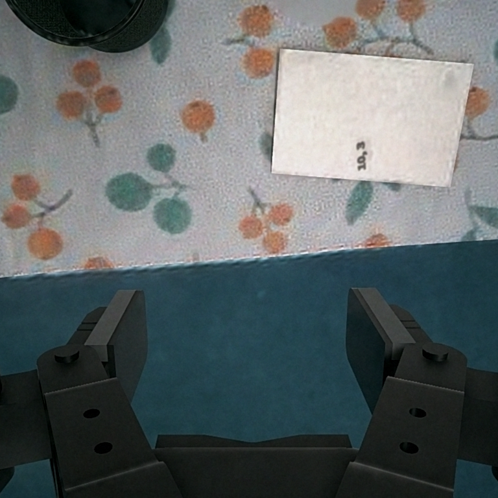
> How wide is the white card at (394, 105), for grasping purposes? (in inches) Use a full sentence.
To fit around the white card at (394, 105), the fingers should spread 3.6 inches.
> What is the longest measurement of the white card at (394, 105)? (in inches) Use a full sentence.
From one end to the other, the white card at (394, 105) is roughly 5.6 inches.
